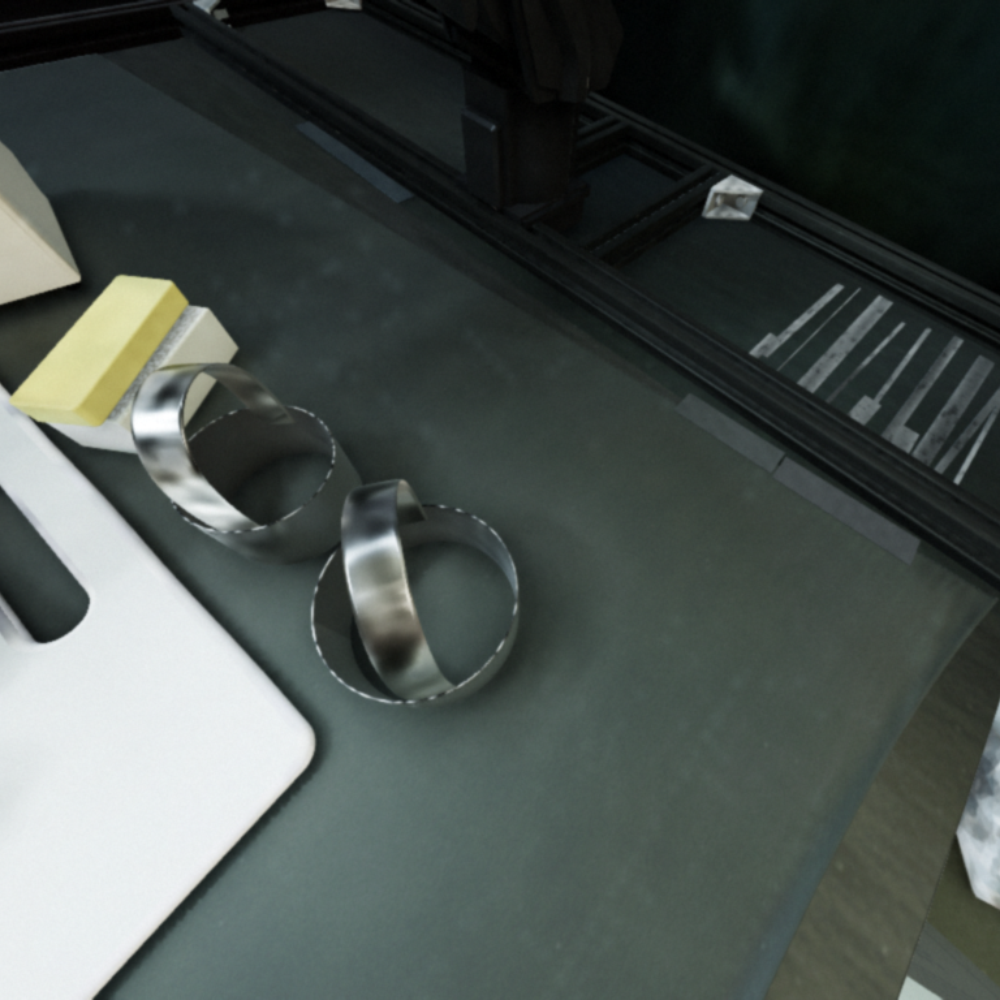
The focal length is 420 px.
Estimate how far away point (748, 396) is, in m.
0.215
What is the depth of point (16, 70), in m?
0.333
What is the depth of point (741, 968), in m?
0.125
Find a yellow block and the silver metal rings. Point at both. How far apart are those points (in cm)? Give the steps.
Yellow block: at (82, 374), depth ~ 15.9 cm
Silver metal rings: at (378, 587), depth ~ 9.2 cm
Offset in the image plane ~ 15.4 cm
Depth offset = 15.9 - 9.2 = 6.7 cm
Straight-line distance = sqrt(offset in the image plane**2 + depth offset**2) = sqrt(15.4**2 + 6.7**2) = 16.8 cm
